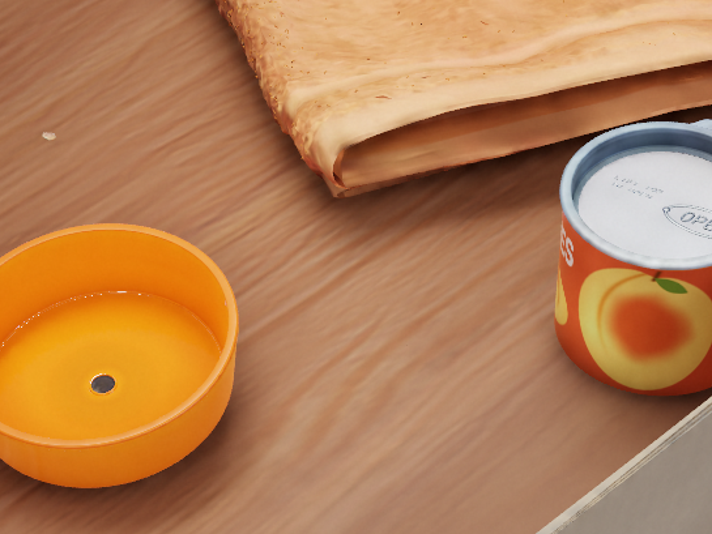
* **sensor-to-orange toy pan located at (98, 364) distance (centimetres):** 111.5
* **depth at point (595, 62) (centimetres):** 117.6
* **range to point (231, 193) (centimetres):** 118.3
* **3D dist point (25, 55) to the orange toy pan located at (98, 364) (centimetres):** 16.1
